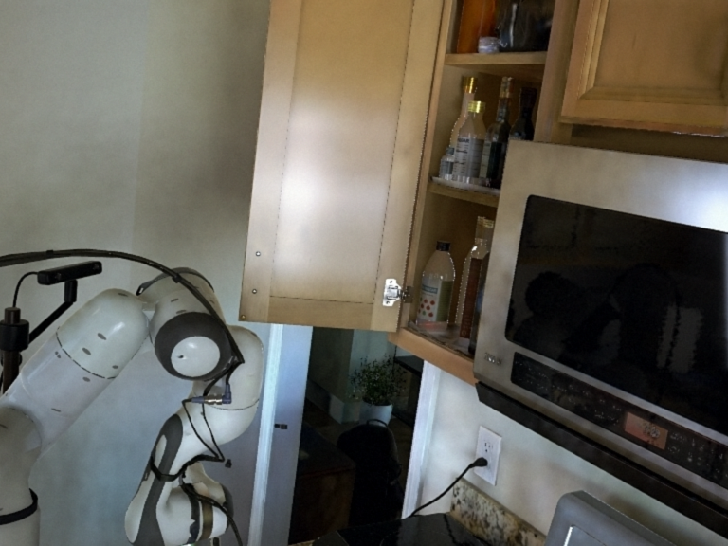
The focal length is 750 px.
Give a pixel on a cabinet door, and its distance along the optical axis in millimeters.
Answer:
[374,63], 1458 millimeters

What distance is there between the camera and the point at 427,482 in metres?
2.006

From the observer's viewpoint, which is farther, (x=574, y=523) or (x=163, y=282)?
(x=574, y=523)

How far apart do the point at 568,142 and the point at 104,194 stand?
1654mm

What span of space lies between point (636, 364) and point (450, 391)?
3.251 feet

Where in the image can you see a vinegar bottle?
[440,264]

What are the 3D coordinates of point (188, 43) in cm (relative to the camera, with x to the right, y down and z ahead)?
(-56.1, -73.4, 241.8)

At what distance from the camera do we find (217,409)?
1.184 meters

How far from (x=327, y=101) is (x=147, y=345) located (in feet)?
1.978

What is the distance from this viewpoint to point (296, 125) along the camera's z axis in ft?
4.769

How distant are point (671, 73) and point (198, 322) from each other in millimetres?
737

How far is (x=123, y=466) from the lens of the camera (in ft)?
8.609

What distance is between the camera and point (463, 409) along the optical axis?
1886mm

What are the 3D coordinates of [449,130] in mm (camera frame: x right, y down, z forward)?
(179, -297, 1569)

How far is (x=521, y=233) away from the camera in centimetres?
113.9

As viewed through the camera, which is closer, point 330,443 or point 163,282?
point 163,282

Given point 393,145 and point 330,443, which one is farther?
point 330,443

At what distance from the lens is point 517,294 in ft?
3.762

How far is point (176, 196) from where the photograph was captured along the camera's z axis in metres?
2.510
